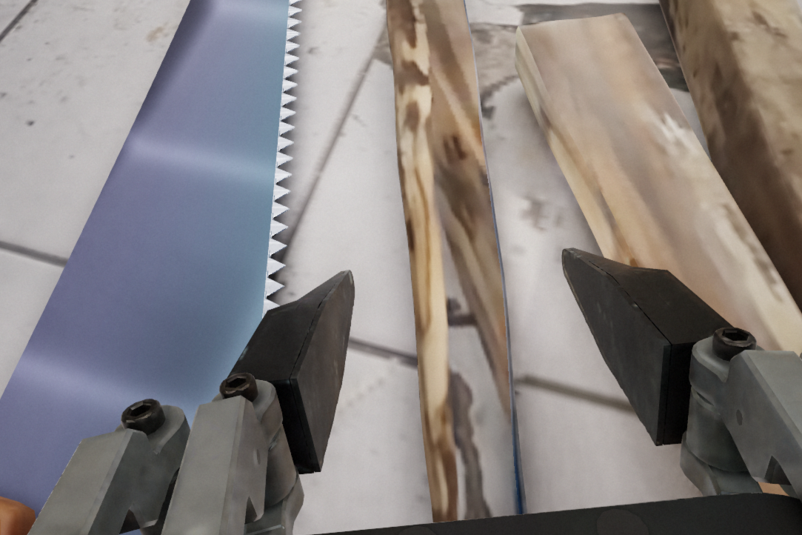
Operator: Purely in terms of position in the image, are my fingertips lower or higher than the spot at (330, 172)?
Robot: The fingertips are lower in the image.
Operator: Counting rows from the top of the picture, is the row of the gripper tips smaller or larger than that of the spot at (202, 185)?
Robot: The row number is larger for the gripper tips.
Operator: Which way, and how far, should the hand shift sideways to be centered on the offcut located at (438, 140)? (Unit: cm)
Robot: About 0.4 cm to the left.
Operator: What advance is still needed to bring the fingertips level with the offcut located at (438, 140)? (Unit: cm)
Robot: Something like 3.7 cm.
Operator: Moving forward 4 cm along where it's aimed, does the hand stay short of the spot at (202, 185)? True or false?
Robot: true
